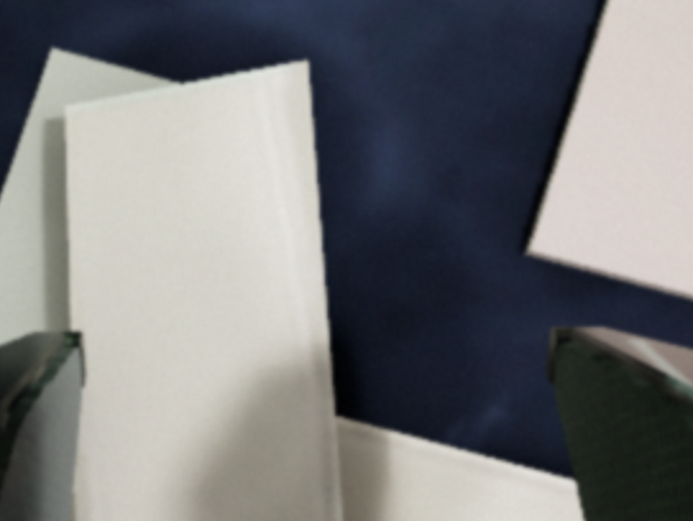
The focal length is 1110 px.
1. How far is the short strip at <645, 182> from the spot at <438, 514>? Reply in plain English.
Estimated: 53 millimetres.
2. how far away is the spot at <323, 371> from the camera in this shot
Reply in plain English.
Depth: 135 millimetres.
3. How far is the short strip at <645, 182> from me, looking through this camera? Reply in plain English.
Around 153 millimetres.
4. Along the viewing direction, how far away is the spot at <566, 277>? Reply in plain English.
153 millimetres from the camera.
5. Does the camera see the spot at <315, 346> at a greater distance than the spot at <553, 157>?
No.
6. Find the distance between the spot at <438, 514> and the camera. Reply in plain English.
Depth: 139 millimetres.
7. What depth would a depth sensor at the camera report for the spot at <308, 517>? Reply in plain English.
I'd say 131 millimetres.
8. How far is it from the spot at <308, 517> over to the spot at <315, 346>? Reply in plain English.
I get 20 millimetres.
